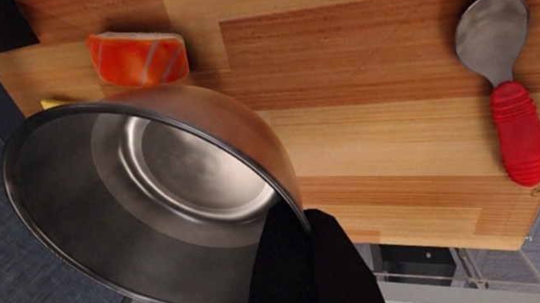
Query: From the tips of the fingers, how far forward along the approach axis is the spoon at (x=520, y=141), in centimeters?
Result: 4.7 cm forward.
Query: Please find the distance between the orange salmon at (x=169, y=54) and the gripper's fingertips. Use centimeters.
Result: 11.4 cm in a straight line.
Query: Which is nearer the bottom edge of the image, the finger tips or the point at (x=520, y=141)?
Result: The finger tips are closer to the bottom edge than the point at (x=520, y=141).
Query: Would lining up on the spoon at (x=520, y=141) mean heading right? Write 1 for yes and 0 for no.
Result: 1
